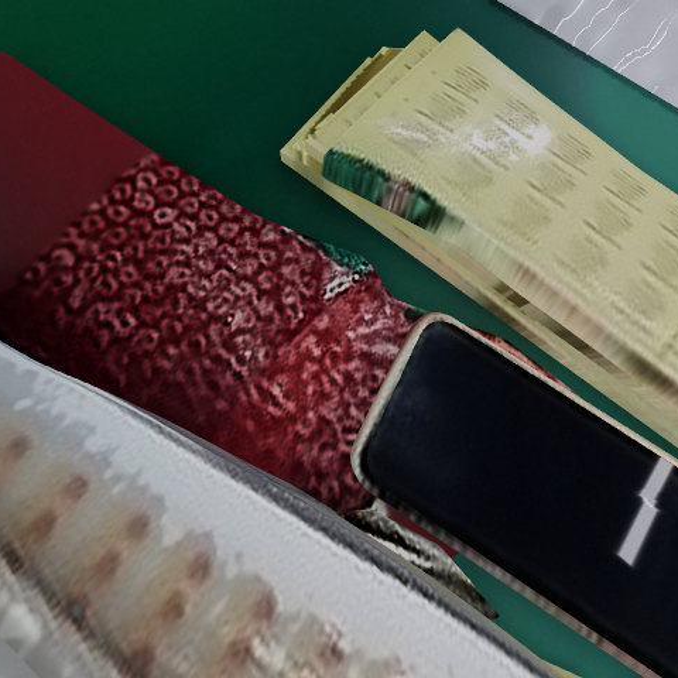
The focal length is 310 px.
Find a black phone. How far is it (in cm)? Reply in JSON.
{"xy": [623, 579], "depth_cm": 11.8}
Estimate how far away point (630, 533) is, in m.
0.12
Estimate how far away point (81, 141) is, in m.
0.15
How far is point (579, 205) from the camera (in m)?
0.13
